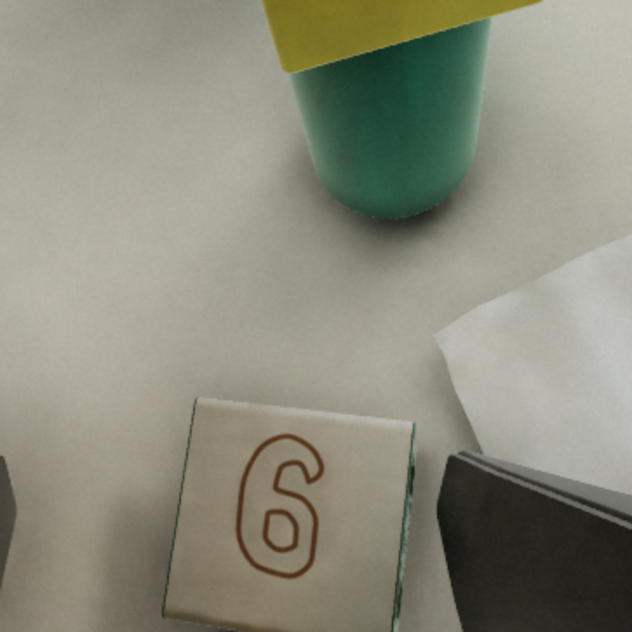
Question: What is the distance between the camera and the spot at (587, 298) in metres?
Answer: Approximately 0.15 meters

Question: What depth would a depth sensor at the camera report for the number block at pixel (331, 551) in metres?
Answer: Approximately 0.12 meters

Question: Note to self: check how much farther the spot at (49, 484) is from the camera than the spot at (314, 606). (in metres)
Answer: Approximately 0.04 meters

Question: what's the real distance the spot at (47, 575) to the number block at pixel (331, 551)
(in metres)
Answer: Approximately 0.06 meters

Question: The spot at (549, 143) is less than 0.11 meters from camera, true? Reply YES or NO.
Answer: NO

